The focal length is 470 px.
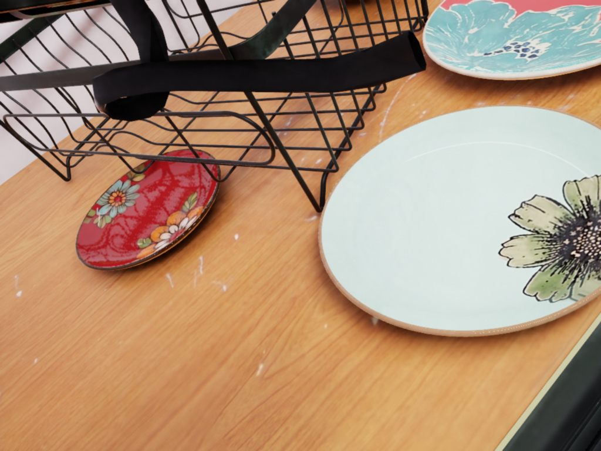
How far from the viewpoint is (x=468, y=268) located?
0.288 meters

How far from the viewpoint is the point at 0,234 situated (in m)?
0.575

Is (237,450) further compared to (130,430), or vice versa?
(130,430)

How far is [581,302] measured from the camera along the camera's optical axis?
233 mm

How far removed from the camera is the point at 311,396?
0.917 feet

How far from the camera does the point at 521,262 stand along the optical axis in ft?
0.910

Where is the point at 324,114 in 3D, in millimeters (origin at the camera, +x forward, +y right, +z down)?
(481, 25, -114)

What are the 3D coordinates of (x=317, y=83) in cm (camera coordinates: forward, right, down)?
(11.0, 0.4, -3.3)

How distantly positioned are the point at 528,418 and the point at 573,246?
0.100 m

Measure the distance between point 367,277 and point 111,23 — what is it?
60.2 centimetres

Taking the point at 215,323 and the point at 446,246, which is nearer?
the point at 446,246

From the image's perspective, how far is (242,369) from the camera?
311 millimetres

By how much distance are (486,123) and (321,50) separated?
23.9 centimetres

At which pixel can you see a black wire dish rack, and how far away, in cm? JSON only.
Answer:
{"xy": [57, 80], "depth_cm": 38.6}

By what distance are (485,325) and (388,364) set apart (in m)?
0.061

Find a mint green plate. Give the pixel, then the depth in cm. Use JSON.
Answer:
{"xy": [423, 196], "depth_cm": 34.3}

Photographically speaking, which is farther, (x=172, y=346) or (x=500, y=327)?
(x=172, y=346)

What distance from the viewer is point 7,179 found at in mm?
685

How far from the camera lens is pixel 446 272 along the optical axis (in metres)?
0.292
